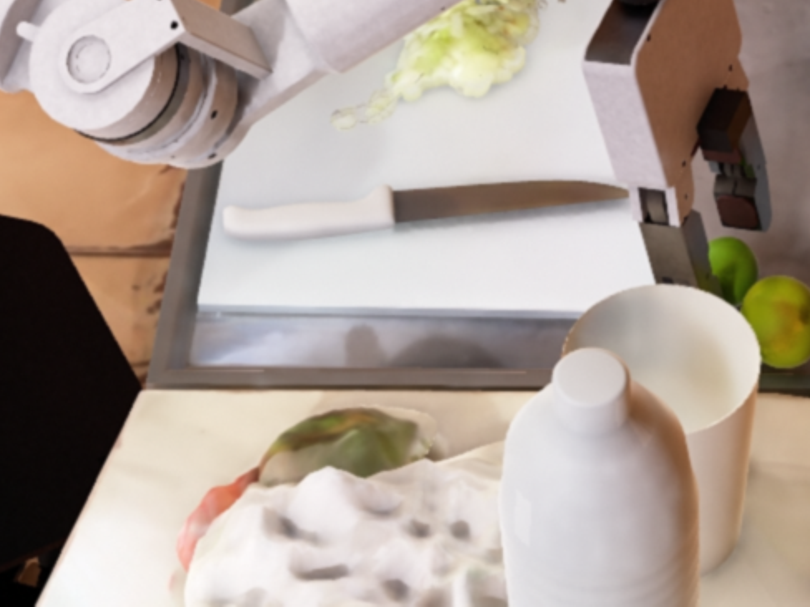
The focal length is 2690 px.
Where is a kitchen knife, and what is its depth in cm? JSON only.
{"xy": [442, 204], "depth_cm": 208.7}
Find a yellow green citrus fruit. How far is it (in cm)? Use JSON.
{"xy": [789, 327], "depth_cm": 192.1}
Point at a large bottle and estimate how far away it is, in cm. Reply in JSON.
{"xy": [621, 498], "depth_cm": 153.5}
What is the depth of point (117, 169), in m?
3.369
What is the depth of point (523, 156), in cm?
213.0
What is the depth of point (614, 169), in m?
1.841
